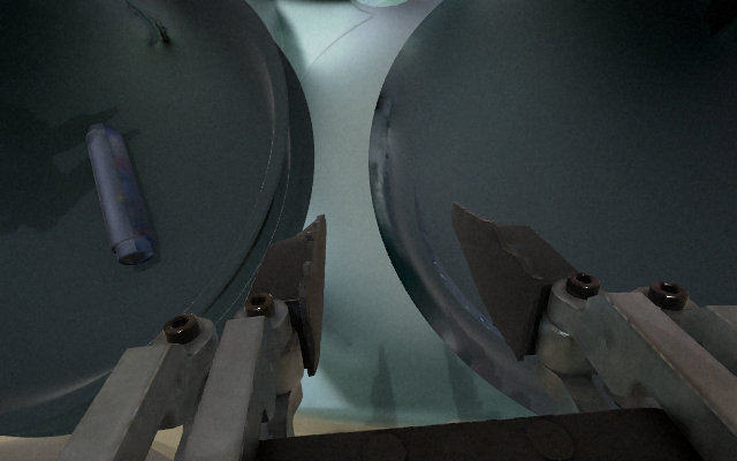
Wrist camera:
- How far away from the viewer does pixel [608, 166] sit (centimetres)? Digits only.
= 29.3
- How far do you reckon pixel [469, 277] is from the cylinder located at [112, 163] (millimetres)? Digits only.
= 291
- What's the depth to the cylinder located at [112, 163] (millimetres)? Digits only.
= 280
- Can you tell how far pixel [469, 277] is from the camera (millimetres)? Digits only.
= 269
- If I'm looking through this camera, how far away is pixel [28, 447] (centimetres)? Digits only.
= 41.6
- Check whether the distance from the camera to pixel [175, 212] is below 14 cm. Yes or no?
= no
